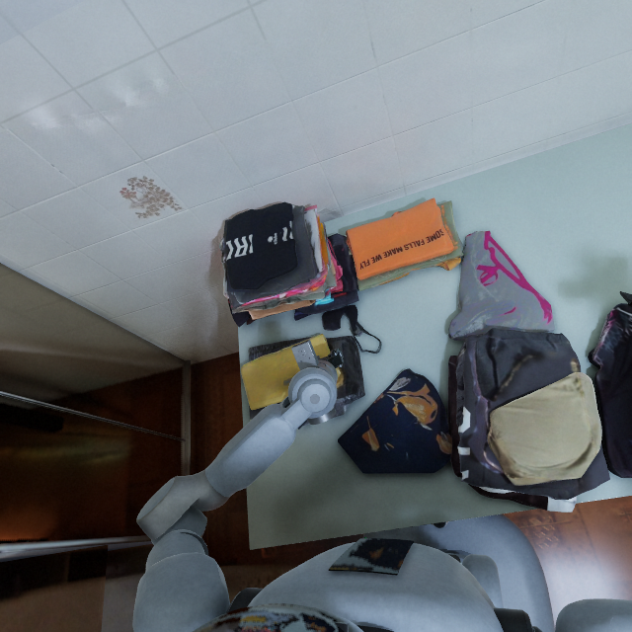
Input: Could you tell me how far apart the folded charcoal garment seen at [519, 370] and the navy floral garment seen at [386, 444] really are?
Output: I'd say 33.8 centimetres.
Input: Camera-to-navy floral garment seen at [386, 444] range?
Output: 101.0 centimetres, roughly.
Input: How far is the folded charcoal garment seen at [519, 370] from me, looking through this camera?
Output: Roughly 90.3 centimetres from the viewpoint.
Input: Give me the difference in range between the surface at [240, 582] and the surface at [430, 246], the first being farther.
Output: My estimate is 58.4 centimetres.
Input: How much distance separates the camera from the surface at [192, 125]?
Output: Close to 99.7 centimetres.
Input: Please estimate how far the beige cloth seen at [547, 424] lies from the surface at [533, 123].
Output: About 77.1 centimetres, straight-line.
